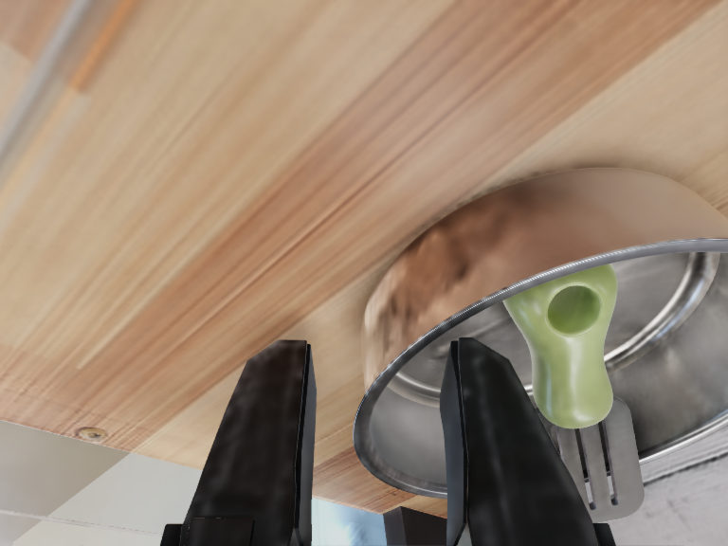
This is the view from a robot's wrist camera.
Give the depth of the surface at (288, 352) relative to the camera.
Answer:
3.8 inches
is the surface at (644, 324) further away than 10 inches from cam
(yes/no)
Answer:
no
Depth-wise, the surface at (671, 427) or the surface at (307, 497): which comes first?
Answer:
the surface at (307, 497)
Where along the depth axis is the surface at (223, 515), counting from the camera?
Answer:
2.9 inches
Compute the depth of the surface at (401, 350) in camera coordinates.
Answer:
3.4 inches
please estimate depth for the surface at (507, 464)
Answer:
3.1 inches
Judging from the image, how far is the surface at (288, 352) from the surface at (644, 324)?
Answer:
4.0 inches
